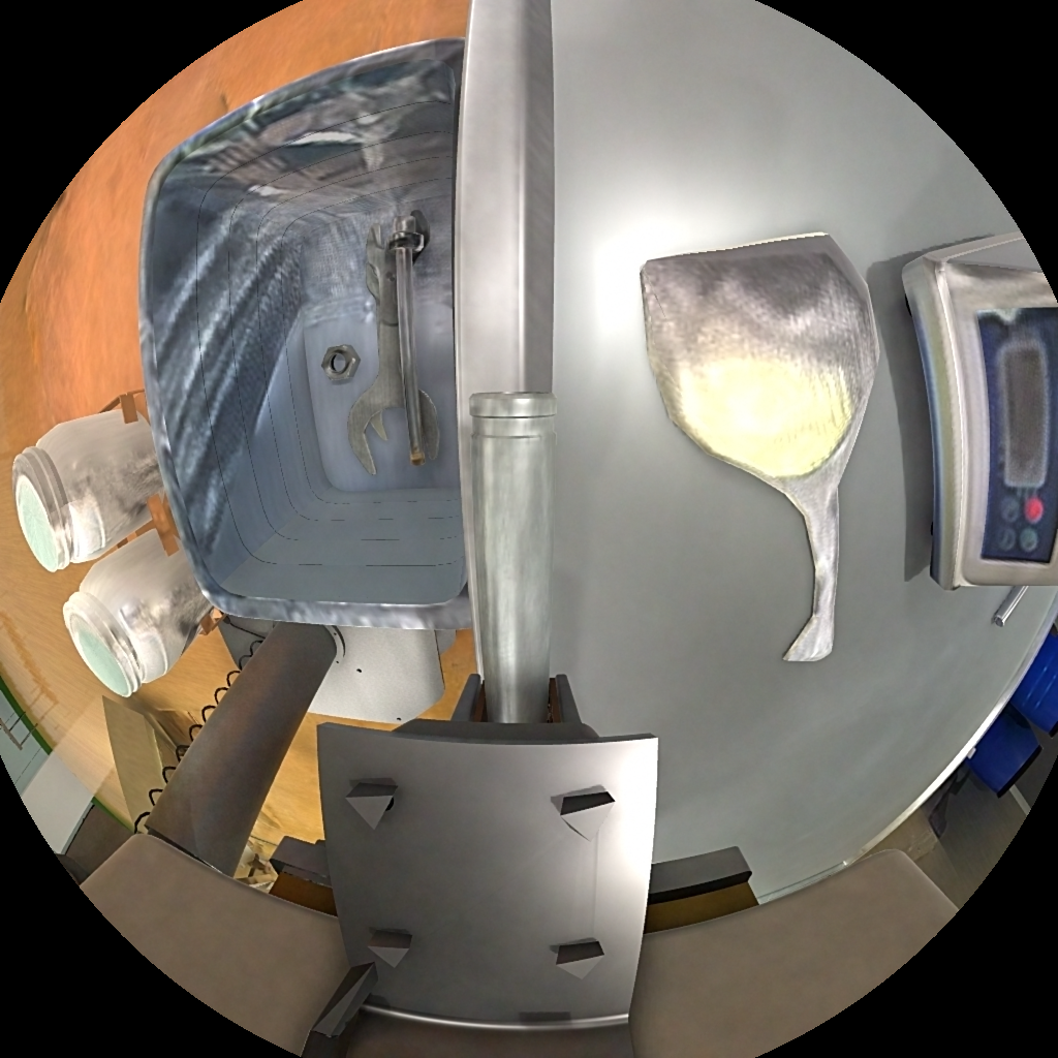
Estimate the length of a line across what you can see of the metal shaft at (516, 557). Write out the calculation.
True size ≈ 1.8 cm
Edge pixels: (475, 557), (553, 557)
Size in the image = 553 − 475 = 78 px
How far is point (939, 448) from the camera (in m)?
0.145
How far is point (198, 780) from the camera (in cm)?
34.9
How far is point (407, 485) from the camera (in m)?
0.548
